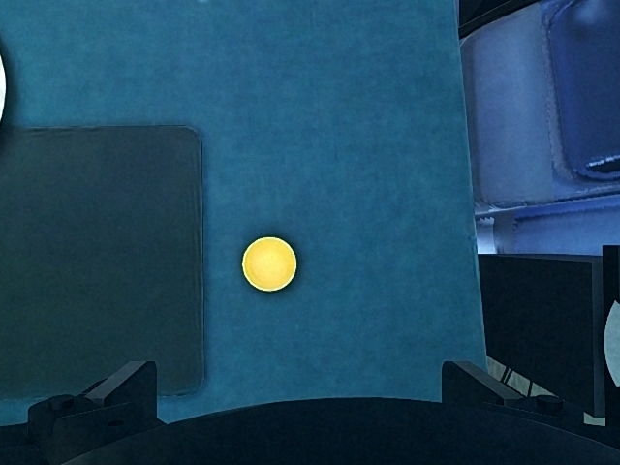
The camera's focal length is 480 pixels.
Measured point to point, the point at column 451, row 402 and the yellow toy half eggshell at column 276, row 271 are 0.30 meters apart.
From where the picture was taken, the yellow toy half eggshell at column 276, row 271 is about 0.43 meters away.
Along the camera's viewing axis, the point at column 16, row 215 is 0.42 meters out.
